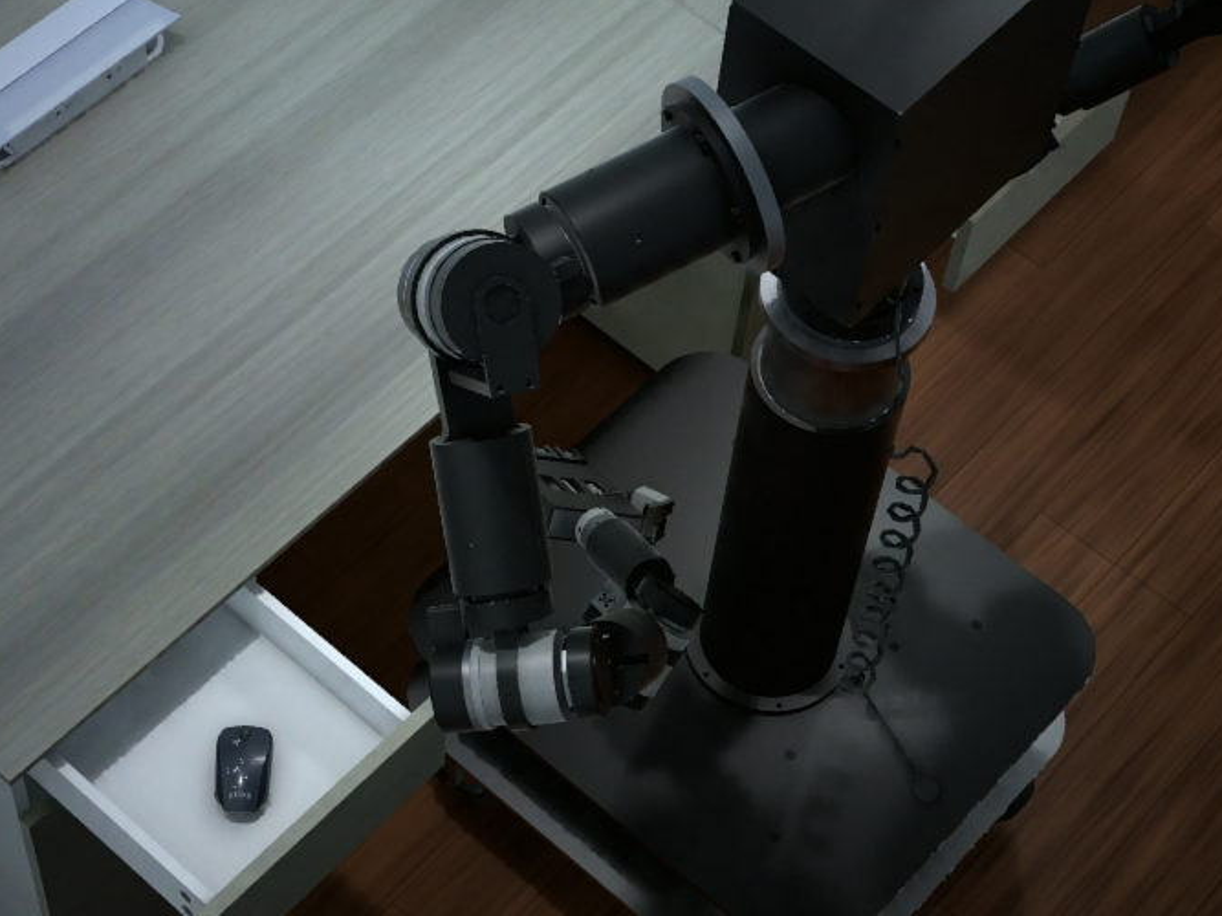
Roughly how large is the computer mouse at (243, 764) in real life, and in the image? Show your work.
Real size ≈ 9.4 cm
Edges: (243, 725), (243, 815)
Apparent size = 815 - 725 = 90 px
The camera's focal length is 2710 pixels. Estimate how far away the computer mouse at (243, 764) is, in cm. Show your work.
Depth = focal length · real size / apparent size = 2710 · 9.4 / 90 = 283.0 cm
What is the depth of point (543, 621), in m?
3.048
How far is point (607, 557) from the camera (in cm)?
249.3
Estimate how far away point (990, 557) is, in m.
3.146
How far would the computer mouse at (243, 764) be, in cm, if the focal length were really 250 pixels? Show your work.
Depth = focal length · real size / apparent size = 250 · 9.4 / 90 = 26.1 cm
